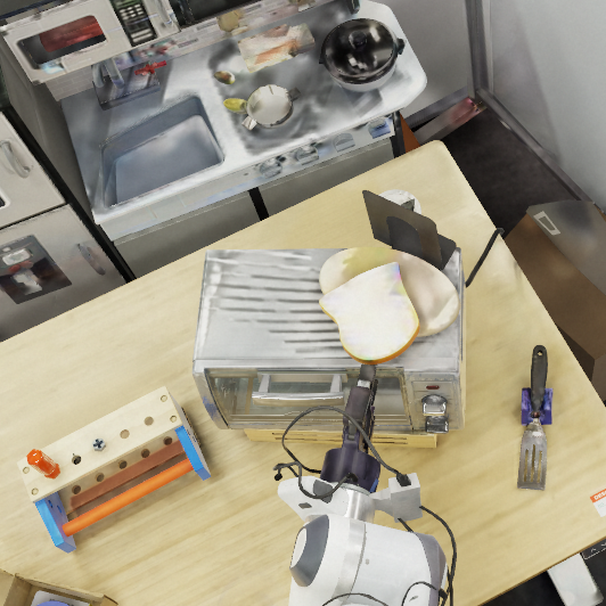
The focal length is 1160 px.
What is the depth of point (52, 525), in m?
1.74
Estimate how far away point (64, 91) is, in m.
2.20
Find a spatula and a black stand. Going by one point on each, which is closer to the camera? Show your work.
Spatula: at (542, 412), depth ≈ 181.7 cm
Black stand: at (424, 238), depth ≈ 164.5 cm
Depths: 164.5 < 181.7
Closer: black stand
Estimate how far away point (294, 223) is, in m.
2.05
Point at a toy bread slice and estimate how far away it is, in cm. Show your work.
Position in the image: (375, 299)
Opposite edges: (355, 277), (395, 357)
Size in the image = sqrt((395 - 355)^2 + (357 - 277)^2) = 89 px
Physical size ≈ 13.4 cm
Distance = focal length * physical size / size in the image = 1160 * 13.4 / 89 = 174.7 cm
